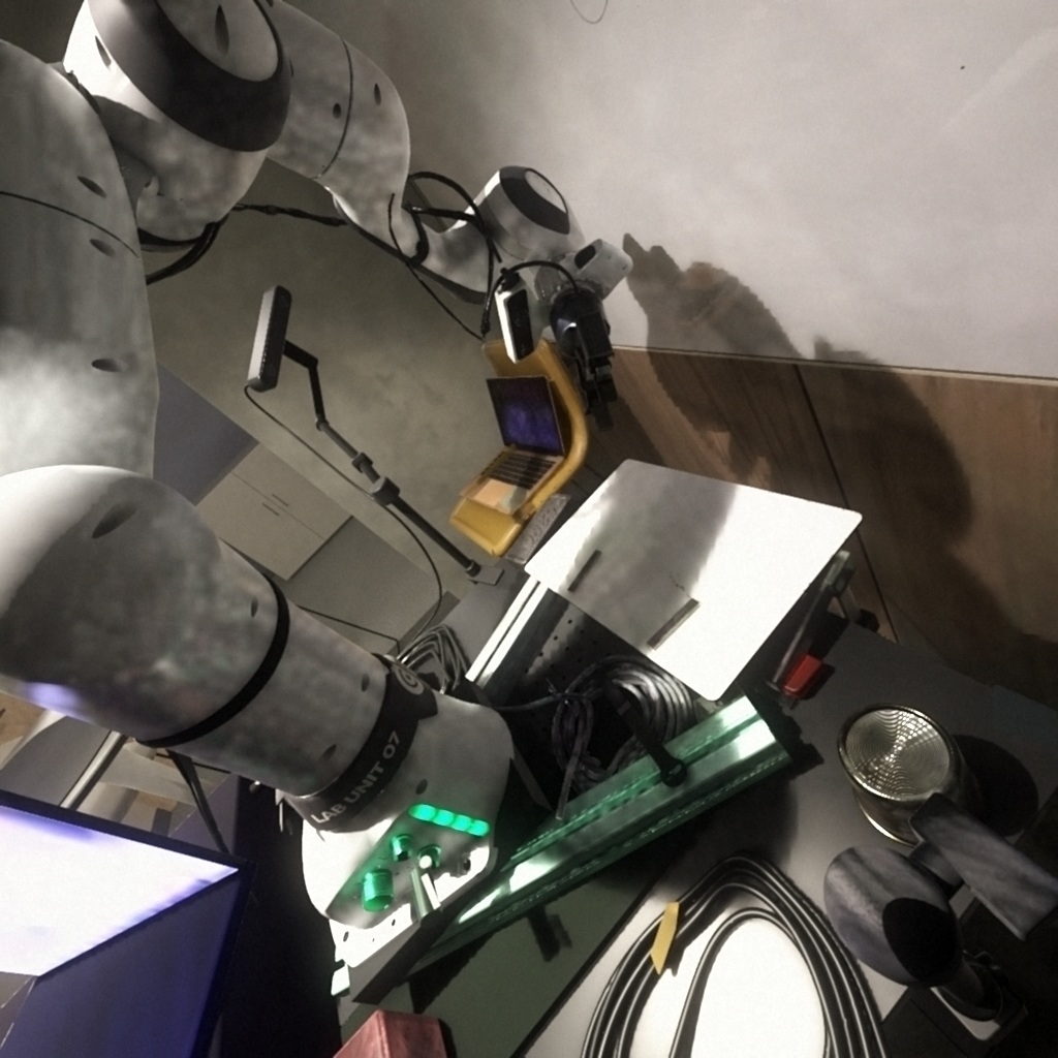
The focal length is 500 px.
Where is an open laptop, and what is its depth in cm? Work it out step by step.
Pixel: (525, 408)
Edge pixels: (503, 513), (535, 376)
Apparent size = sqrt((535 - 503)^2 + (513 - 376)^2) = 141 px
Physical size ≈ 34.5 cm
Distance from the camera = focal length * physical size / apparent size = 500 * 34.5 / 141 = 122.3 cm
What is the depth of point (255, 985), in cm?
42.7
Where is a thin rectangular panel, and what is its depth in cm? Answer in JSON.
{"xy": [712, 546], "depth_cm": 47.5}
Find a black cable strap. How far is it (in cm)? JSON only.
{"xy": [652, 744], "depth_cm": 39.1}
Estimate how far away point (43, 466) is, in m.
0.289
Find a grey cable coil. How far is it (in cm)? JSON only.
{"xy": [574, 756], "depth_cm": 42.4}
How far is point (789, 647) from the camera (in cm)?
39.4
